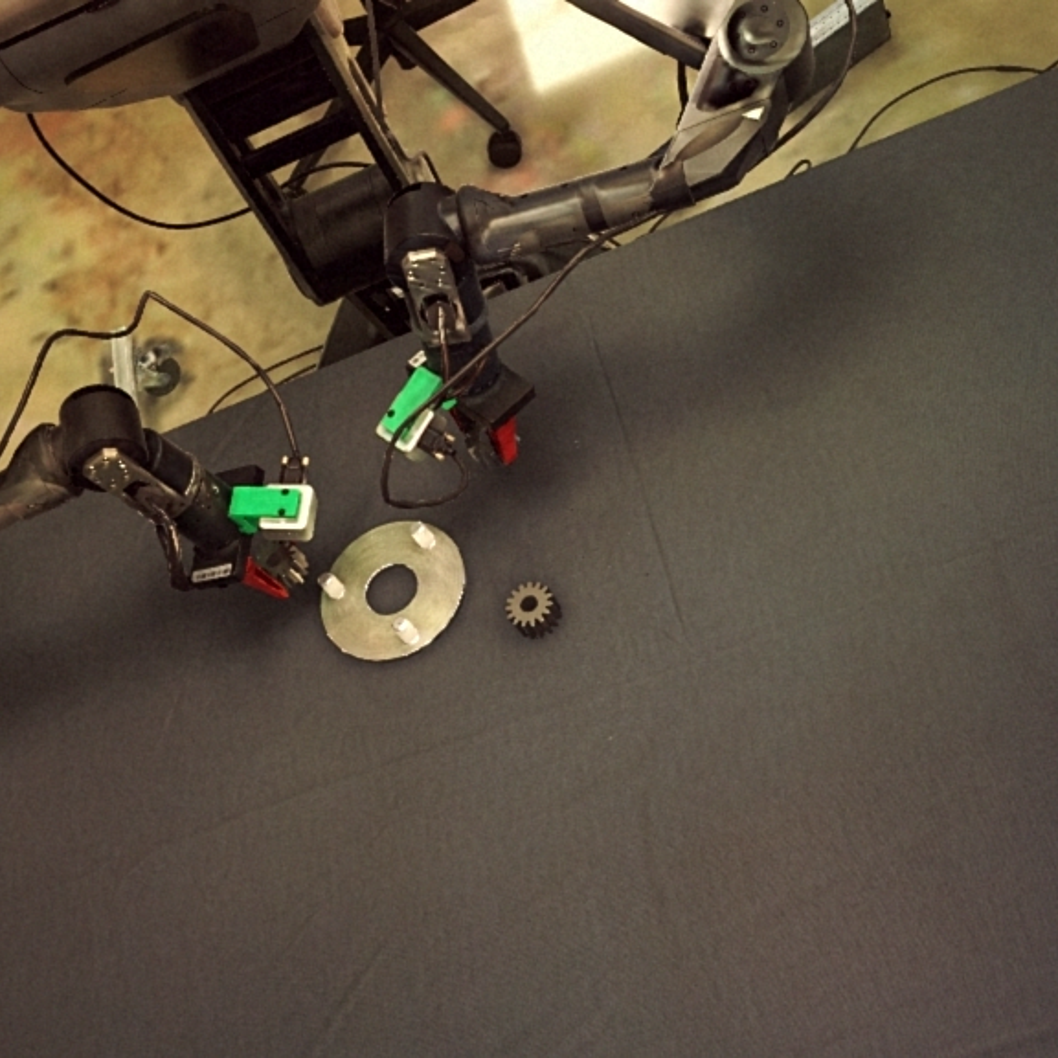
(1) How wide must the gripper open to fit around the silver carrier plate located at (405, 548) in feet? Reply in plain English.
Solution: Probably around 0.4 feet.
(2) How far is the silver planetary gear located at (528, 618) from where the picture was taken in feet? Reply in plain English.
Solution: 4.8 feet or so.
